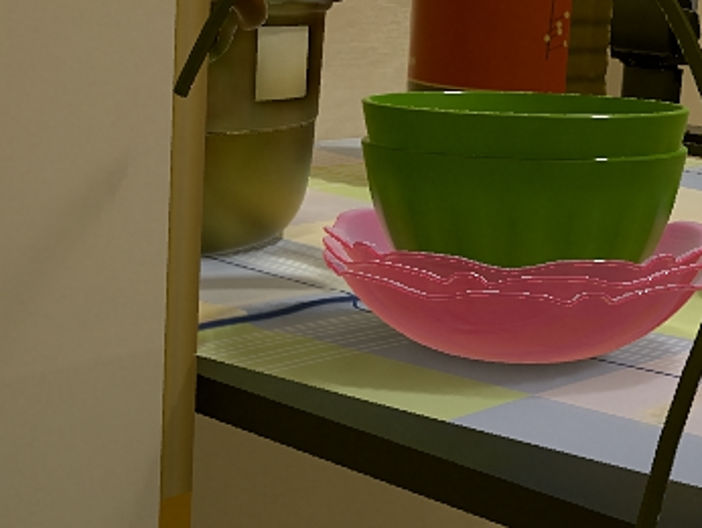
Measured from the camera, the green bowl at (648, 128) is 61.6 cm away.
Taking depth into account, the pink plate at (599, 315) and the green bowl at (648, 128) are 8.2 cm apart.
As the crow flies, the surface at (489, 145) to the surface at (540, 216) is 3.7 cm.
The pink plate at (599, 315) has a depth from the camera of 61.0 cm.
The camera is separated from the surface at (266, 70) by 82.8 cm.
